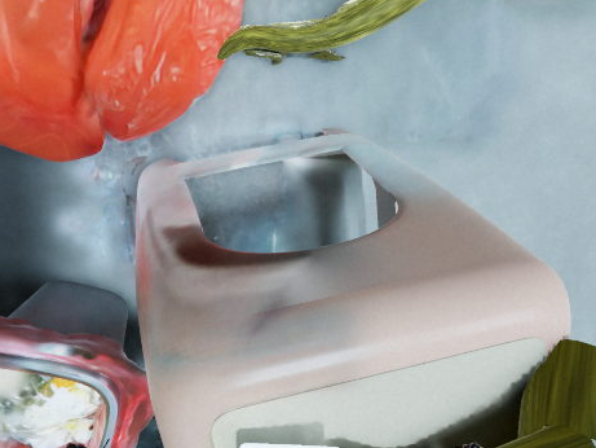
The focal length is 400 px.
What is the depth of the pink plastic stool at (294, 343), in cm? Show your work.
Physical size ≈ 24.2 cm
Edges: (148, 390), (545, 263)
Apparent size = √((545 − 148)² + (390 − 263)²) = 417 px
Depth = focal length × physical size / apparent size = 400 × 24.2 / 417 = 23.2 cm
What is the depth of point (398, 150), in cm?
68.2
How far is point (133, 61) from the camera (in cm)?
47.4
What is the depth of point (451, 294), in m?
0.230
